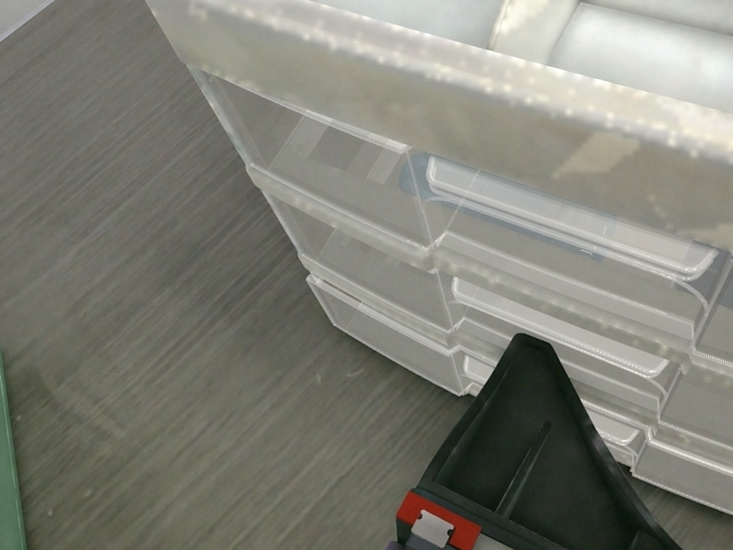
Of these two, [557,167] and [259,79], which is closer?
[557,167]

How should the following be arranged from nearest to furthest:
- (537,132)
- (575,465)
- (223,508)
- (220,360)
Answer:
(537,132), (575,465), (223,508), (220,360)

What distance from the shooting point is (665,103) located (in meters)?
0.13

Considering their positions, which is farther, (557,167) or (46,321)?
(46,321)

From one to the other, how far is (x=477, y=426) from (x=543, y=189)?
97 mm

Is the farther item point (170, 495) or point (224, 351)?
point (224, 351)

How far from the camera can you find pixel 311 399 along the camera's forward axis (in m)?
0.37

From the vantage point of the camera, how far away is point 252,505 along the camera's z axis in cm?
35.2

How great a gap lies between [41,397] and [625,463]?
29.6cm

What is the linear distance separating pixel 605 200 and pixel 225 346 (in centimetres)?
26.9

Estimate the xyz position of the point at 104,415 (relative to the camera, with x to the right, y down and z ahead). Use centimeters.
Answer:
(-13.6, 7.3, 38.9)

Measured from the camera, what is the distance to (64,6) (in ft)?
1.79

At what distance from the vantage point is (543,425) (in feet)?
0.78

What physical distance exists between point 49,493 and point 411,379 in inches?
7.49

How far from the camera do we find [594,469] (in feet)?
0.75

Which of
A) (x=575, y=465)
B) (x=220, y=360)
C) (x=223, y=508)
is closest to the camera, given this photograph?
(x=575, y=465)

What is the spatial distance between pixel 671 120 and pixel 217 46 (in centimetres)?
11.3

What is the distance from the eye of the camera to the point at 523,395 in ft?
0.81

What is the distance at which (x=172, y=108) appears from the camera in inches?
18.82

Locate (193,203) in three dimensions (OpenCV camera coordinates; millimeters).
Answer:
(-101, -42, 440)

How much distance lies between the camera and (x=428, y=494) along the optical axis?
19.5 cm

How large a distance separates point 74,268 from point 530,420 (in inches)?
11.84

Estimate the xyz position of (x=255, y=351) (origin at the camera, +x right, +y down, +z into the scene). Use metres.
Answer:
(-0.058, 0.039, 0.388)
